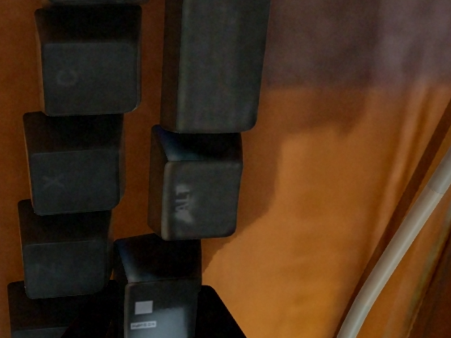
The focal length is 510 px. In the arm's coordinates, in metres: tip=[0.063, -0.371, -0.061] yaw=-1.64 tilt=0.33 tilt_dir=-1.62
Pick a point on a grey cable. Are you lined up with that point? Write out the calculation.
Grey cable: pixel (417, 219)
Where the gripper would land: (147, 283)
Offset right in the picture ≈ 0.064 m
Offset up in the picture ≈ 0.010 m
Picture right, in the arm's axes = (cos(yaw), sin(yaw)) = (cos(-1.64), sin(-1.64)) = (-0.069, -0.998)
Picture up, in the arm's axes = (-sin(yaw), cos(yaw)) = (0.998, -0.069)
Move = offset right · picture right + offset up · picture up = 0.064 · (-0.069, -0.998) + 0.010 · (0.998, -0.069) = (0.006, -0.065) m
Target = tip + move = (0.063, -0.371) + (0.006, -0.065) = (0.069, -0.436) m
Distance to move = √(0.006² + (-0.065)²) = 0.065 m
Lined up (within 0.02 m)? 0.065 ≥ 0.02, so no
